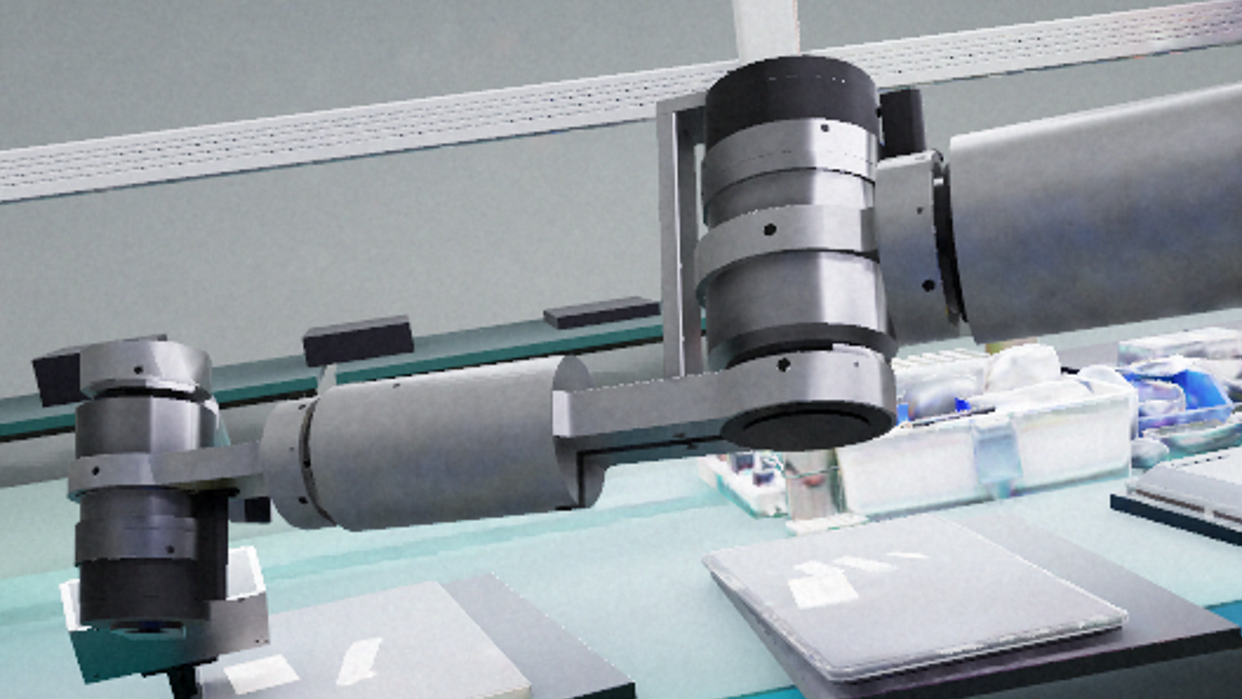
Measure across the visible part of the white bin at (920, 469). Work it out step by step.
True size ≈ 32.5 cm
Edges: (840, 469), (1128, 419)
Size in the image = √((1128 - 840)² + (469 - 419)²) = 292 px
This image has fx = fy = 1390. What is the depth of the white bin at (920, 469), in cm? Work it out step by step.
Distance = focal length · true size / size in the image = 1390 · 32.5 / 292 = 154.7 cm
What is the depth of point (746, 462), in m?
1.644
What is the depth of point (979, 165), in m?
0.514
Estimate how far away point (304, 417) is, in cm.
60.9
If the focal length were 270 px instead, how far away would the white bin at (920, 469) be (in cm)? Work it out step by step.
Distance = focal length · true size / size in the image = 270 · 32.5 / 292 = 30.1 cm
